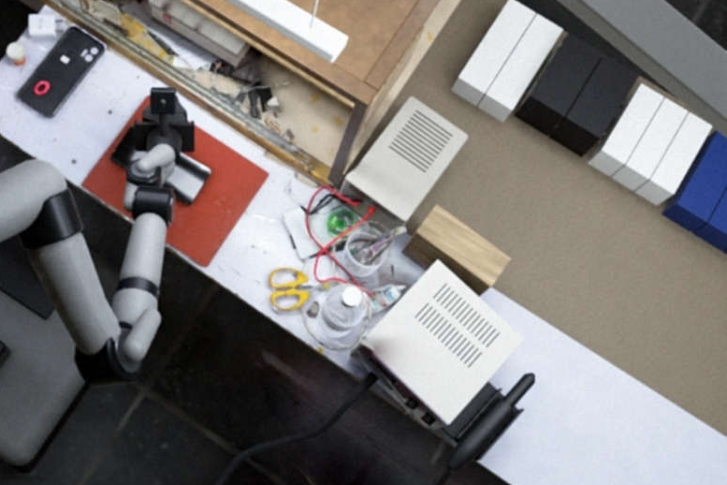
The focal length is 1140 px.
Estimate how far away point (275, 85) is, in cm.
206.2
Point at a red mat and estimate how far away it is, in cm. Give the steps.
Pixel: (236, 182)
Edges: (170, 245), (232, 149)
Size in pixels = sqrt((232 - 170)^2 + (245 - 149)^2) = 114 px
True size ≈ 20.8 cm
Distance from the camera = focal length * true size / size in pixels = 1140 * 20.8 / 114 = 208.0 cm
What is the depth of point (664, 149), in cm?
200.6
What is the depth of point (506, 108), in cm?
203.5
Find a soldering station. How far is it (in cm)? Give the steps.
Pixel: (441, 344)
Edges: (399, 403), (489, 307)
Size in pixels = sqrt((489 - 399)^2 + (403 - 307)^2) = 132 px
True size ≈ 22.4 cm
Distance from the camera = focal length * true size / size in pixels = 1140 * 22.4 / 132 = 193.5 cm
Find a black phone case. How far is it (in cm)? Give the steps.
Pixel: (61, 79)
Edges: (31, 109), (89, 35)
Size in pixels = sqrt((89 - 31)^2 + (109 - 35)^2) = 94 px
True size ≈ 17.8 cm
Distance from the camera = focal length * true size / size in pixels = 1140 * 17.8 / 94 = 215.9 cm
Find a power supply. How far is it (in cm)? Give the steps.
Pixel: (420, 149)
Edges: (372, 145), (431, 189)
Size in pixels = sqrt((431 - 372)^2 + (189 - 145)^2) = 74 px
True size ≈ 12.1 cm
Distance from the camera = focal length * true size / size in pixels = 1140 * 12.1 / 74 = 186.4 cm
